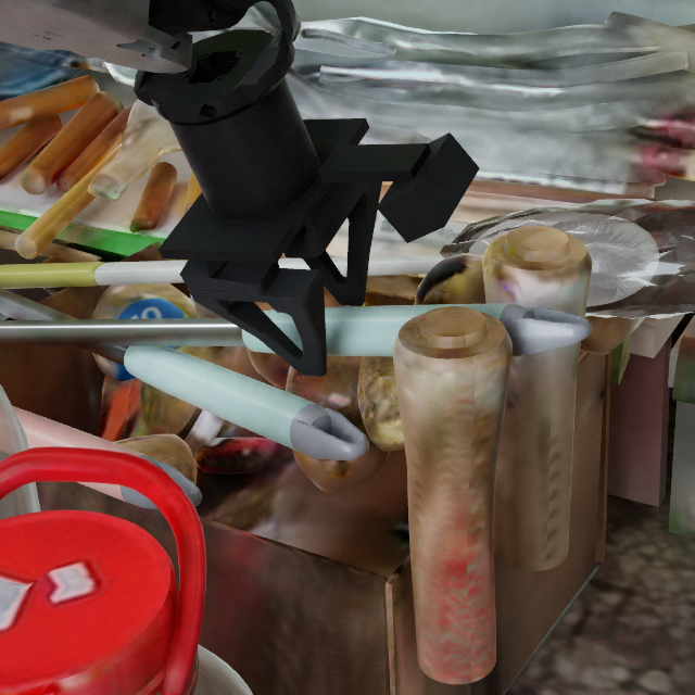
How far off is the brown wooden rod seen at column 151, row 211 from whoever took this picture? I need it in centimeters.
112.5
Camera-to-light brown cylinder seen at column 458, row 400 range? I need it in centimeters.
64.7
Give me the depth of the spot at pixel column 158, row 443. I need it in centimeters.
82.8
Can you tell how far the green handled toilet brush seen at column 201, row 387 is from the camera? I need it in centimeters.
77.6
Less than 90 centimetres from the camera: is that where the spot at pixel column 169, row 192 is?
No.
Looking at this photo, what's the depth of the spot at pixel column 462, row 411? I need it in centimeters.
65.0
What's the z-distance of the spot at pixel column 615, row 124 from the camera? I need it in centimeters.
104.4
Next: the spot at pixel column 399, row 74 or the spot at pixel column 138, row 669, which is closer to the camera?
spot at pixel column 138, row 669
